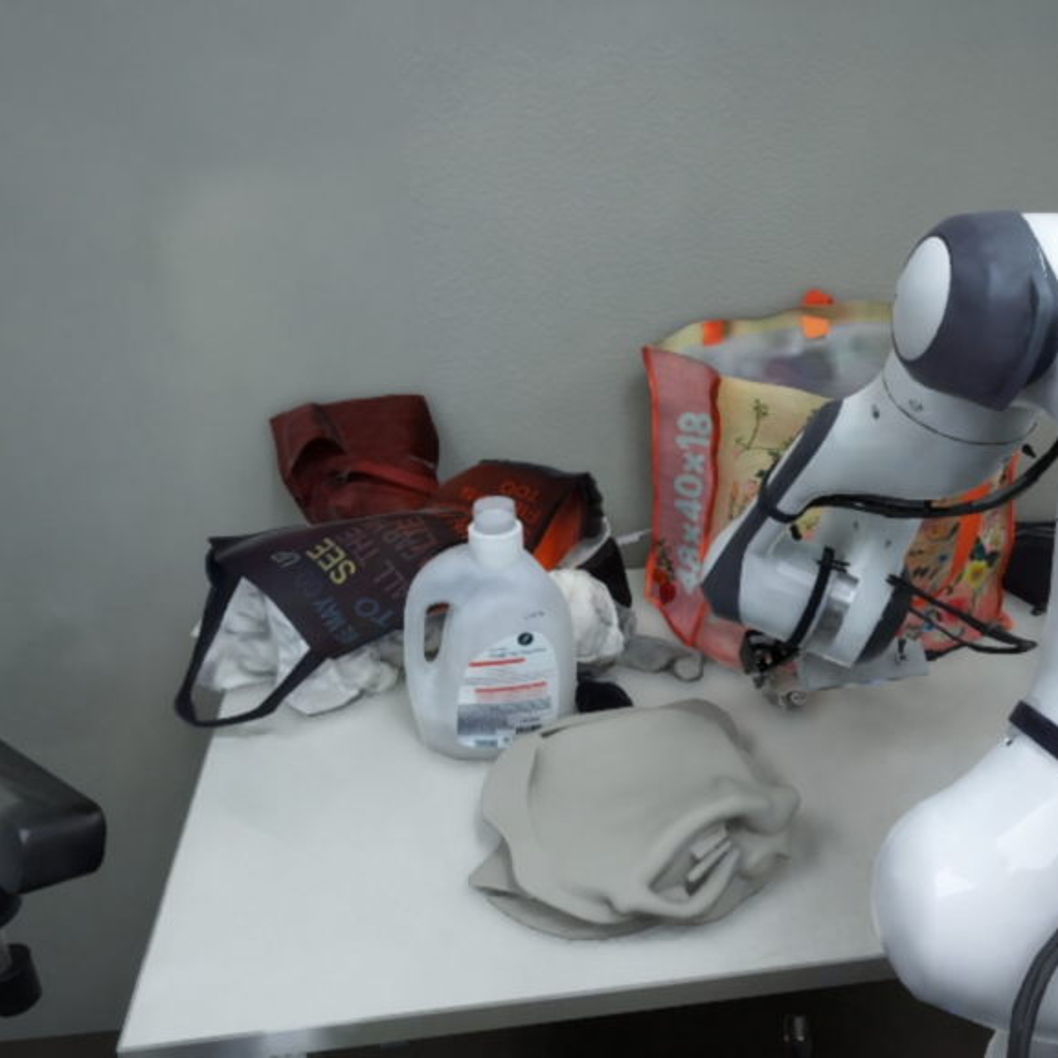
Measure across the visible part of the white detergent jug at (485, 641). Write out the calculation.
Real span ≈ 19.0 cm
Edges: (404, 645), (574, 638)
Span in the image = √((574 - 404)² + (645 - 638)²) = 170 px
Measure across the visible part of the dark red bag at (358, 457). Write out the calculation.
Real span ≈ 22.1 cm
Edges: (279, 468), (438, 447)
Span in the image = √((438 - 279)² + (468 - 447)²) = 160 px
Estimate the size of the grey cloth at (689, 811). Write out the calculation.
Real span ≈ 28.3 cm
Edges: (501, 839), (798, 796)
Span in the image = √((798 - 501)² + (839 - 796)²) = 300 px
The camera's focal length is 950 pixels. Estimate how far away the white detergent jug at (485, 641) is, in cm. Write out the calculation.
Distance = focal length · real span / span in the image = 950 · 19.0 / 170 = 106.2 cm
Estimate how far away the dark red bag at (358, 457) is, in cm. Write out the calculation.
Distance = focal length · real span / span in the image = 950 · 22.1 / 160 = 131.2 cm
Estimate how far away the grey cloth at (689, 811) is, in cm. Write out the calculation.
Distance = focal length · real span / span in the image = 950 · 28.3 / 300 = 89.6 cm
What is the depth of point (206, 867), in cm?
95.6
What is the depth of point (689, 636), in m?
1.28
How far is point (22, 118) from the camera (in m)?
1.16
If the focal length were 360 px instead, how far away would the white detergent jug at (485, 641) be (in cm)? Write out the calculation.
Distance = focal length · real span / span in the image = 360 · 19.0 / 170 = 40.2 cm
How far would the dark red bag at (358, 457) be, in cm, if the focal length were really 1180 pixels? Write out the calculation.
Distance = focal length · real span / span in the image = 1180 · 22.1 / 160 = 163.0 cm
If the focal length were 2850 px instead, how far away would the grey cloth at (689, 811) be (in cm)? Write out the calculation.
Distance = focal length · real span / span in the image = 2850 · 28.3 / 300 = 268.9 cm
